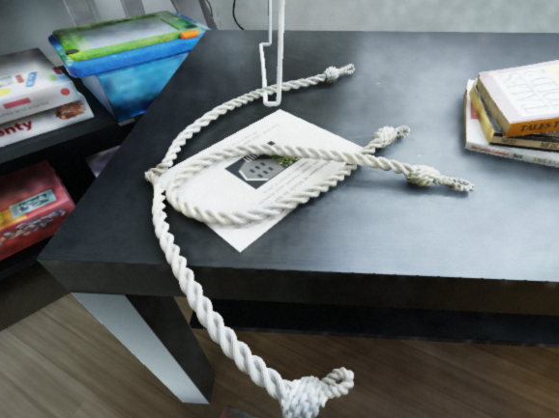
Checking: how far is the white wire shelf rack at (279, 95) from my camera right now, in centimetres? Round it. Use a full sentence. The scene depth at the white wire shelf rack at (279, 95) is 36 cm.
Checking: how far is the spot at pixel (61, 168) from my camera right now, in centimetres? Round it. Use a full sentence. The scene depth at the spot at pixel (61, 168) is 89 cm.
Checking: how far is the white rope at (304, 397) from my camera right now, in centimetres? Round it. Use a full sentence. The scene depth at the white rope at (304, 397) is 17 cm.
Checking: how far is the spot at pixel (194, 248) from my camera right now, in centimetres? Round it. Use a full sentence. The scene depth at the spot at pixel (194, 248) is 24 cm.
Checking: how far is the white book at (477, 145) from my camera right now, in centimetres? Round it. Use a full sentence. The scene depth at the white book at (477, 145) is 31 cm.
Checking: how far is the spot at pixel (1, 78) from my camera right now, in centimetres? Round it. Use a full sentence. The scene depth at the spot at pixel (1, 78) is 62 cm.
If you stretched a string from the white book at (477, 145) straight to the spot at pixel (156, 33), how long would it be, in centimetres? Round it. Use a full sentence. The real-world distance between the white book at (477, 145) and the spot at pixel (156, 33) is approximately 70 cm.
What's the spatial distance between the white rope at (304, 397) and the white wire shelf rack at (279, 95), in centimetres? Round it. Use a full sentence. The white rope at (304, 397) and the white wire shelf rack at (279, 95) sit about 31 cm from each other.
